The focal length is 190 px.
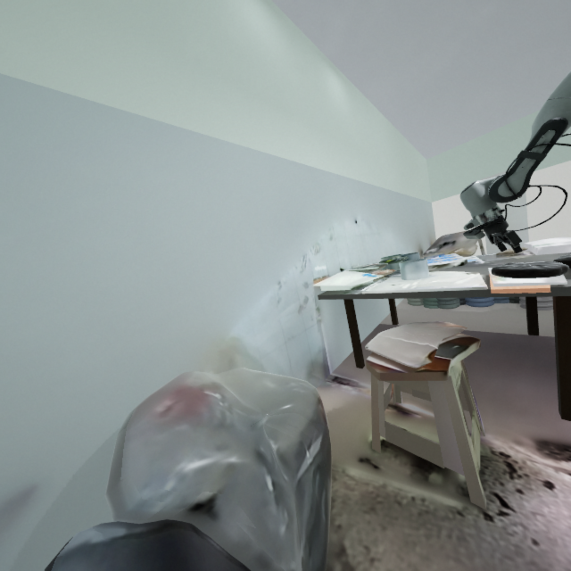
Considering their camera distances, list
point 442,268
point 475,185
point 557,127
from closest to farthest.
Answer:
point 557,127, point 475,185, point 442,268

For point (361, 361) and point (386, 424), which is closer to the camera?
point (386, 424)

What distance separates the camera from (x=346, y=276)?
1543mm

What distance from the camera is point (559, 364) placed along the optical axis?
0.842 meters

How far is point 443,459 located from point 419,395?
361mm

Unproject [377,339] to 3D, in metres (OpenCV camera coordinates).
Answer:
(0.431, 0.252, 0.908)

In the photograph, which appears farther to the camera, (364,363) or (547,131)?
(364,363)

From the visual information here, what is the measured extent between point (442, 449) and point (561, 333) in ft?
2.354

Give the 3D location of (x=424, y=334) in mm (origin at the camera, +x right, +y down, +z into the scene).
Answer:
(612, 214, 858)

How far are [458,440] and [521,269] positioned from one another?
70.1cm

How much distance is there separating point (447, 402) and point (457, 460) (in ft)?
0.694

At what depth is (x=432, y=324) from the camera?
0.933m

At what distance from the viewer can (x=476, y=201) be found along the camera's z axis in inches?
33.41

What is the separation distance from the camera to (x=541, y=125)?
0.664m

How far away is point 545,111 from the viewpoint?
0.664m

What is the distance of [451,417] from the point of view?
2.229ft

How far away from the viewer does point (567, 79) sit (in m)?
0.623
